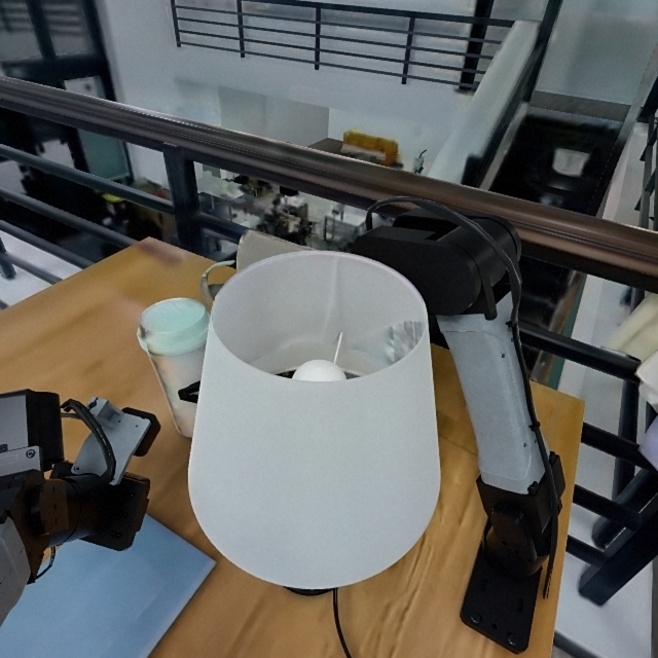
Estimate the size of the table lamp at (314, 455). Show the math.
True span ≈ 25.5 cm
Edges: (314, 250), (314, 595)
Span in pixels = 595 − 250 = 345 px
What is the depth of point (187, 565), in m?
0.50
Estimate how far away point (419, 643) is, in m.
0.46
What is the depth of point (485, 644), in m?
0.46
